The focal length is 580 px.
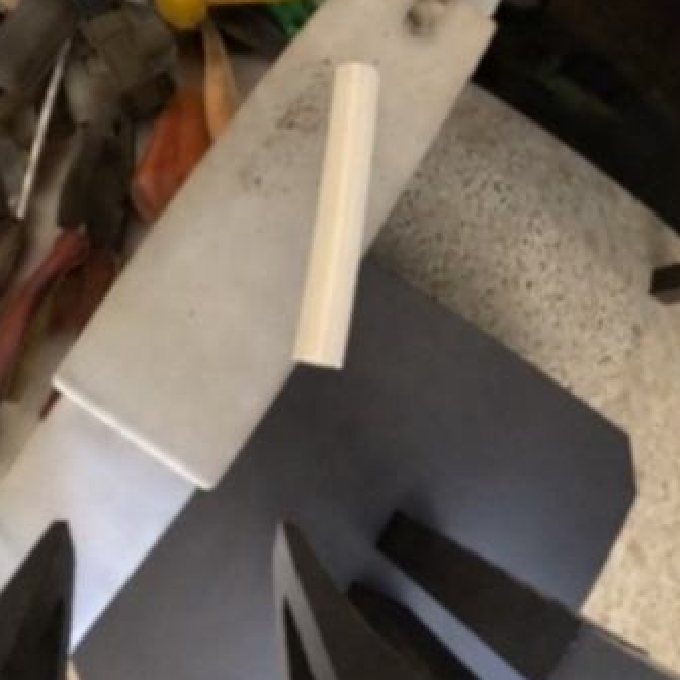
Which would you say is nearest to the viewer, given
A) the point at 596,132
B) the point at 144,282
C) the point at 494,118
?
the point at 144,282

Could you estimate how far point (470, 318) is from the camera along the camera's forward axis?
958 mm

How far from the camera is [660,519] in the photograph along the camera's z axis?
1055 millimetres

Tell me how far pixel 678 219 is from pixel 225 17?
62.5cm

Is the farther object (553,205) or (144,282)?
(553,205)

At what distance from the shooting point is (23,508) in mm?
203

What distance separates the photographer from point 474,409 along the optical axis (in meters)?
0.68

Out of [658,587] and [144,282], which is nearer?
[144,282]

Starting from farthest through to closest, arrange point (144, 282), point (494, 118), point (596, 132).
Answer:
point (494, 118) → point (596, 132) → point (144, 282)

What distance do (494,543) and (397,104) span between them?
1.955 ft

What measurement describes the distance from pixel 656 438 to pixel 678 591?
36.4 centimetres

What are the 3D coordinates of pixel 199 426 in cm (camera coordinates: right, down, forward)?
(-4.7, 2.9, 19.2)

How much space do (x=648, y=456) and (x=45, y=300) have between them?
1.12 meters

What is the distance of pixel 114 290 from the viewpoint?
18.8cm

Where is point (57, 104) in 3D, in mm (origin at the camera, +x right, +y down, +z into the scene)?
(-164, -147, 303)

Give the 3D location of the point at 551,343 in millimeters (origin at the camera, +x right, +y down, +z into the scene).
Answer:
(380, 5, 998)

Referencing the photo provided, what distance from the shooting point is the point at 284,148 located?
8.14 inches

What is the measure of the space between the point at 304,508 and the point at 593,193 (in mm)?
834

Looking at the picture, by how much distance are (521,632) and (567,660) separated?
53 mm

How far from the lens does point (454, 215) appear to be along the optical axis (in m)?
0.96

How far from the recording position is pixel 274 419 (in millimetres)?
618

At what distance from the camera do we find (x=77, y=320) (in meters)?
0.32

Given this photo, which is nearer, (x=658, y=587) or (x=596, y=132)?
(x=596, y=132)
